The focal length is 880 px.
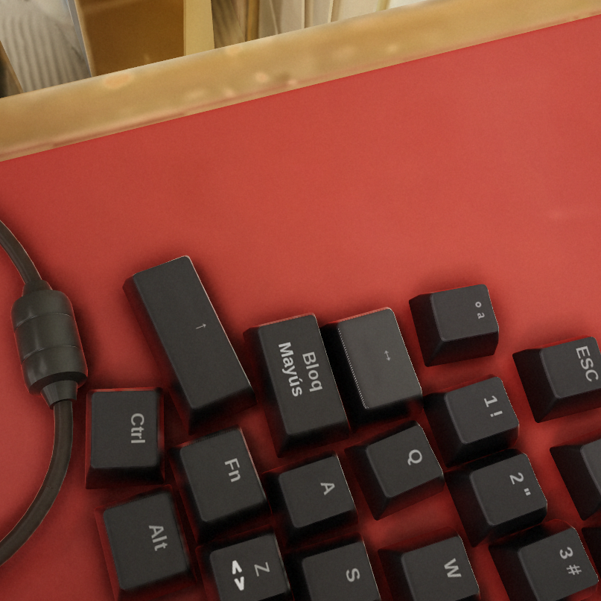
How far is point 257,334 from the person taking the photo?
8.14 inches

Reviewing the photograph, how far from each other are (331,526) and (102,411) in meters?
0.057

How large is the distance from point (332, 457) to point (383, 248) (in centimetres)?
5.8

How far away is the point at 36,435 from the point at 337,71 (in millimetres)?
125

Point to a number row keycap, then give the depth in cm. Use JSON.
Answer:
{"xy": [547, 558], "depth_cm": 19.0}

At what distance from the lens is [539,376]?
0.207 meters

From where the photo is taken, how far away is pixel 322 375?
20.4cm

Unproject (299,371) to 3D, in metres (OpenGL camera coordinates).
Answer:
(0.000, -0.016, -0.204)

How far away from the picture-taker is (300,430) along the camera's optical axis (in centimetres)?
19.8

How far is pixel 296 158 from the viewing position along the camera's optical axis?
0.233 meters

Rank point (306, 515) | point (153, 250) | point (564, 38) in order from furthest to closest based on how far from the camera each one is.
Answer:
point (564, 38)
point (153, 250)
point (306, 515)

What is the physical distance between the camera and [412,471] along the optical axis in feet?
0.645

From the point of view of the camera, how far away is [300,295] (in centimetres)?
22.0

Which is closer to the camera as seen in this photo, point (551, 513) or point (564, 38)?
point (551, 513)

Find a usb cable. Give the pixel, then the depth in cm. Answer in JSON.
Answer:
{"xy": [62, 349], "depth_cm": 19.9}

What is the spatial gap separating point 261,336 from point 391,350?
0.031 m

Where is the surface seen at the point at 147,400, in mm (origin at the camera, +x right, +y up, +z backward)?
(-35, -23, -200)

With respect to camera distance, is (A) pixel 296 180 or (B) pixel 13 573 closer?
(B) pixel 13 573

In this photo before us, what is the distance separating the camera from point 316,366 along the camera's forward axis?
205 mm
